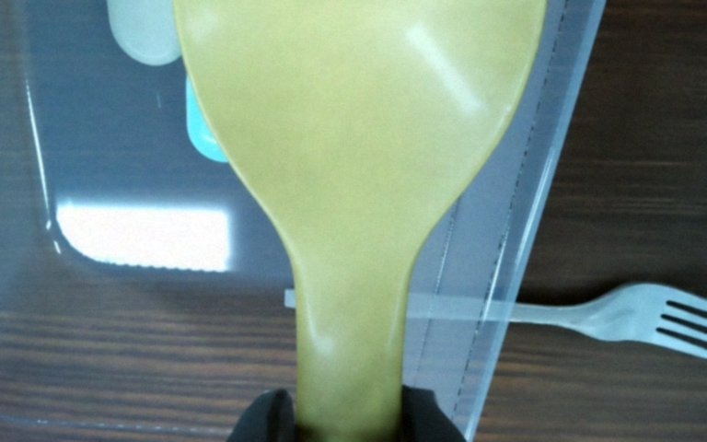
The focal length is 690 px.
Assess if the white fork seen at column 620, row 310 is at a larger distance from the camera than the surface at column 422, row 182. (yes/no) yes
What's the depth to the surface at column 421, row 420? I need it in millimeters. 80 millimeters
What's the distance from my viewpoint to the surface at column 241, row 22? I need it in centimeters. 6.5 centimeters
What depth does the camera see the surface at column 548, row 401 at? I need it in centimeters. 27.8 centimeters
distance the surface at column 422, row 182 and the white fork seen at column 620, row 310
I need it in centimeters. 20.4 centimeters
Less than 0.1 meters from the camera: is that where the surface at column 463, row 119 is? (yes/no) yes
